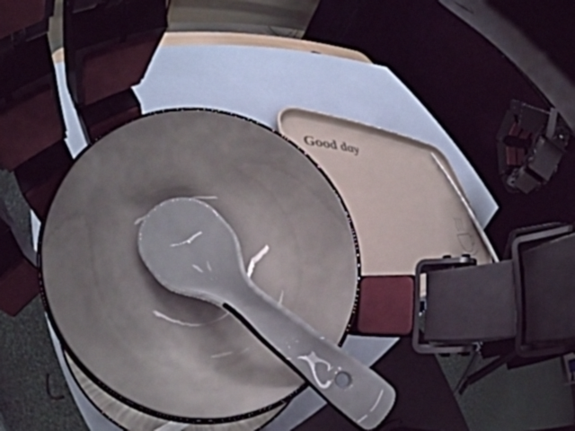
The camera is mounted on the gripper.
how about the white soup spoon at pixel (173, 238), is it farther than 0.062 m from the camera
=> yes
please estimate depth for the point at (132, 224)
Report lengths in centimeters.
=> It's about 11.5 cm away.
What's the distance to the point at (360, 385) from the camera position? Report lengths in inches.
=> It's roughly 2.7 in from the lens.
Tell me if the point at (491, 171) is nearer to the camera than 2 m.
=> yes
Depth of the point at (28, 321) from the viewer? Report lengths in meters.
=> I'd estimate 0.487 m.
